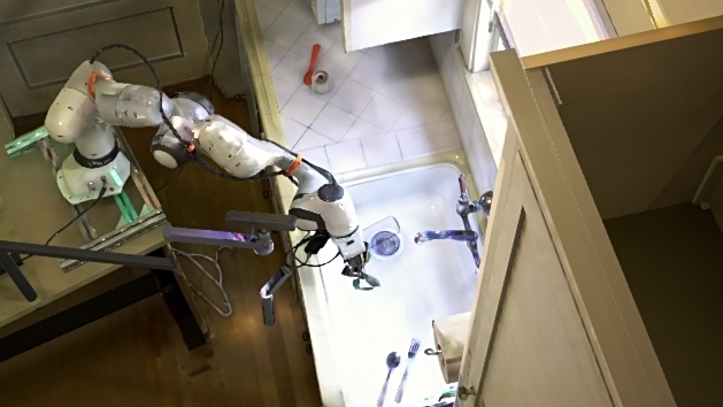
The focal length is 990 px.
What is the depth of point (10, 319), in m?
2.910
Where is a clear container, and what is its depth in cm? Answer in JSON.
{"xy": [391, 229], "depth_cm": 296.9}
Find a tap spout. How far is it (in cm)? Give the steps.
Position in the image: (461, 233)
Edge pixels: (413, 239), (478, 233)
Size in pixels = √((478 − 413)² + (239 − 233)²) = 65 px
True size ≈ 17.8 cm
Distance from the camera = focal length × true size / size in pixels = 990 × 17.8 / 65 = 271.1 cm
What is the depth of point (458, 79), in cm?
280.0
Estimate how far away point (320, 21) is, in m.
3.118
